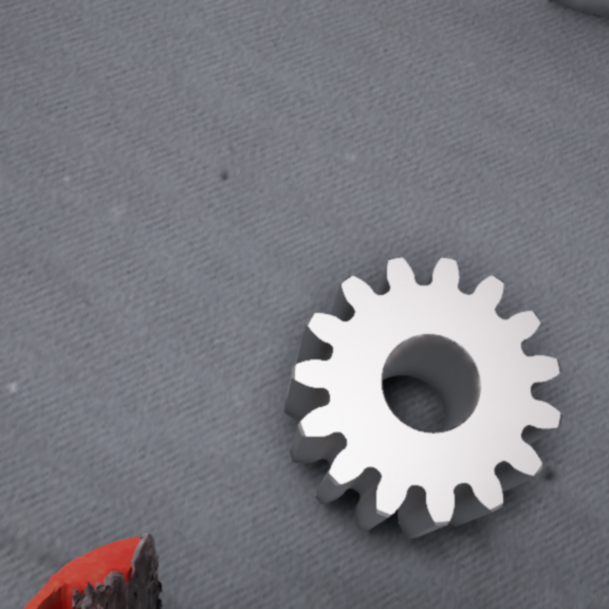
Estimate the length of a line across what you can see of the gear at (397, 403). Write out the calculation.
Actual span ≈ 3.9 cm
Edge pixels: (290, 448), (522, 351)
Span in the image = √((522 - 290)² + (448 - 351)²) = 251 px
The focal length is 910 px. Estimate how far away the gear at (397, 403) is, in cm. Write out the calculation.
Distance from the camera = focal length · actual span / span in the image = 910 · 3.9 / 251 = 14.1 cm
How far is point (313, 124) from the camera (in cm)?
17.8
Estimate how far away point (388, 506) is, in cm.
13.2
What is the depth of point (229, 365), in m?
0.160
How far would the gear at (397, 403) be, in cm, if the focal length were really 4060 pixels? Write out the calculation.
Distance from the camera = focal length · actual span / span in the image = 4060 · 3.9 / 251 = 63.1 cm
